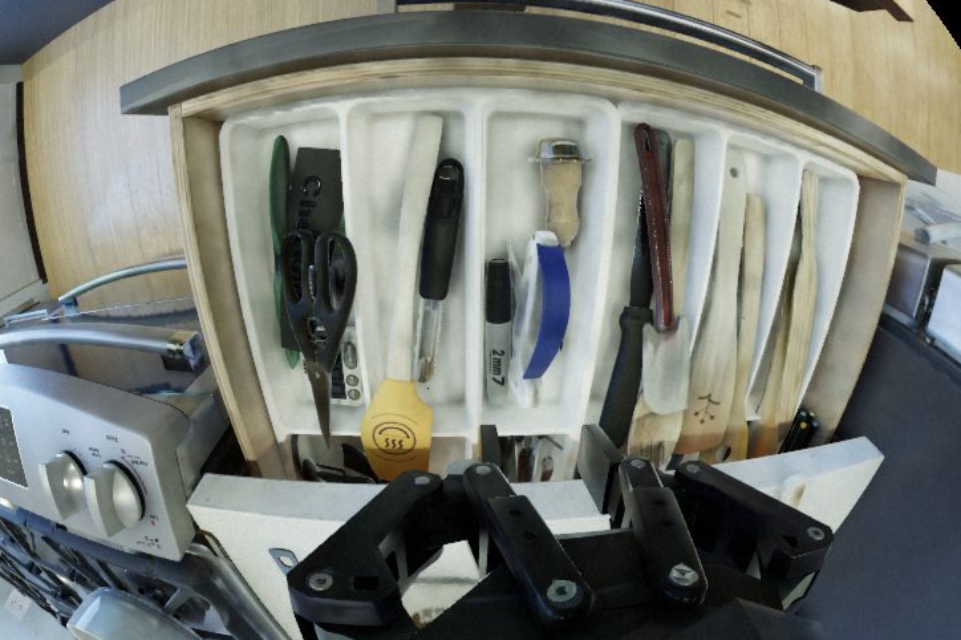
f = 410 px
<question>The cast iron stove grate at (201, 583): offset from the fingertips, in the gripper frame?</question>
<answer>240 mm left, 157 mm down and 44 mm forward</answer>
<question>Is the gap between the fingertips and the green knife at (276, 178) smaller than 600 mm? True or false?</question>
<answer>true</answer>
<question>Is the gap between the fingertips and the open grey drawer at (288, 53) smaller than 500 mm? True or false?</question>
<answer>true</answer>
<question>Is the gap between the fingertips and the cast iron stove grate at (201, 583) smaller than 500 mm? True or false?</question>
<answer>true</answer>
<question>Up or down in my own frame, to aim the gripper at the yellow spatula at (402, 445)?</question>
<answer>down</answer>
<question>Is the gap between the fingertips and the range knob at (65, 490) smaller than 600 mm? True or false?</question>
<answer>true</answer>
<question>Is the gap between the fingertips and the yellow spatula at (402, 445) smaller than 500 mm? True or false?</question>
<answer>true</answer>
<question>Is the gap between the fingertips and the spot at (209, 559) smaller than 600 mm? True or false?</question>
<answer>true</answer>
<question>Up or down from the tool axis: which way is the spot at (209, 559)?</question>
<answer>down</answer>
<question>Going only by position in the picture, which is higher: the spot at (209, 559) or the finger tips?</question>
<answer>the finger tips</answer>
